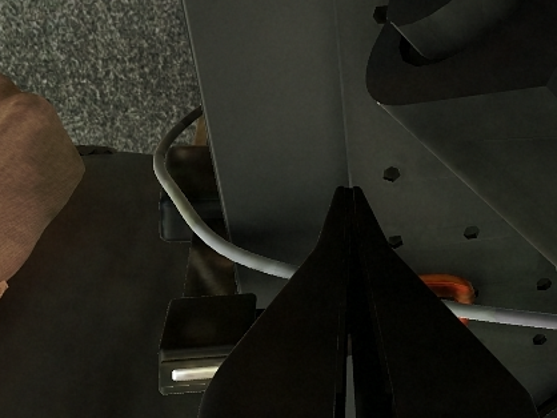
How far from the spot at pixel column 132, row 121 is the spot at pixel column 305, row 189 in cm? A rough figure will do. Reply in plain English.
Just about 89cm.
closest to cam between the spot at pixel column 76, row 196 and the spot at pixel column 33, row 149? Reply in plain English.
It's the spot at pixel column 33, row 149.
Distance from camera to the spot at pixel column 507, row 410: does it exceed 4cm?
Yep
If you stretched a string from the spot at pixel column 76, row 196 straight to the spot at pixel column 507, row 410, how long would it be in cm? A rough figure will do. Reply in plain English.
Looks like 47cm.
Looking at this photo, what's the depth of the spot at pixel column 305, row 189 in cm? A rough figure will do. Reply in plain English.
23cm from the camera.
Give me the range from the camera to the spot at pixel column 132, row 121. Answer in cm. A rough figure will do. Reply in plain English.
108cm or so.
